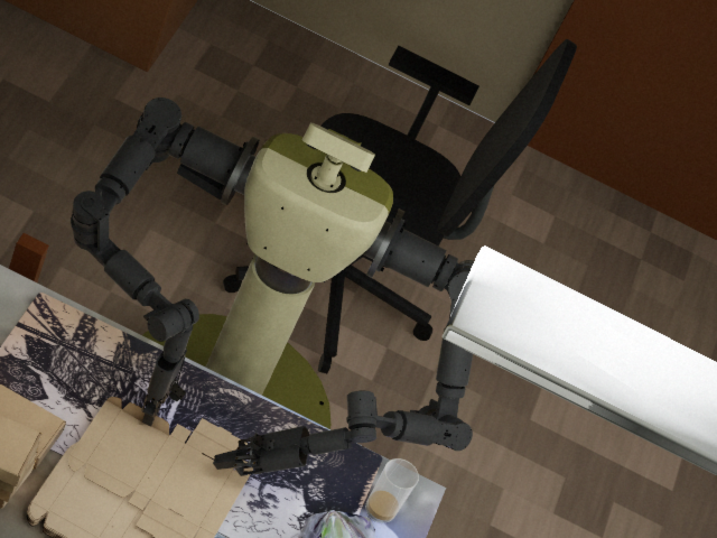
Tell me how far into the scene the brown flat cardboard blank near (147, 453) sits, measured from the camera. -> 15 ft
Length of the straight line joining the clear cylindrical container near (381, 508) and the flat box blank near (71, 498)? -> 2 ft
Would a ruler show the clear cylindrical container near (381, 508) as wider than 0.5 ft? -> nope
